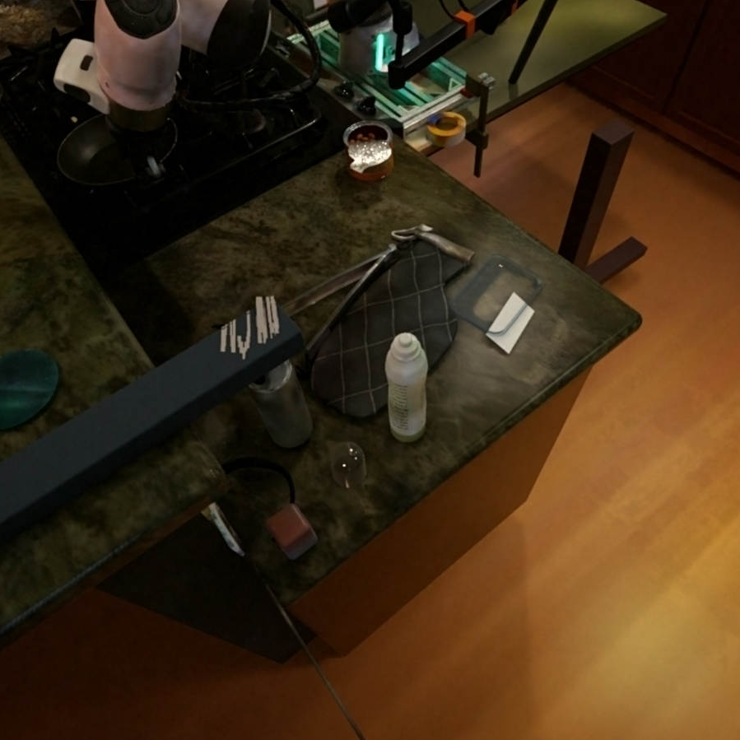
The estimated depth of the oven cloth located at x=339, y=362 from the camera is 808 mm.
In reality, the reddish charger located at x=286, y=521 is 39 mm wide.
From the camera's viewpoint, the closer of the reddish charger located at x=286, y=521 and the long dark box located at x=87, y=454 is the long dark box.
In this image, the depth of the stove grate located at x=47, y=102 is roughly 1170 mm.
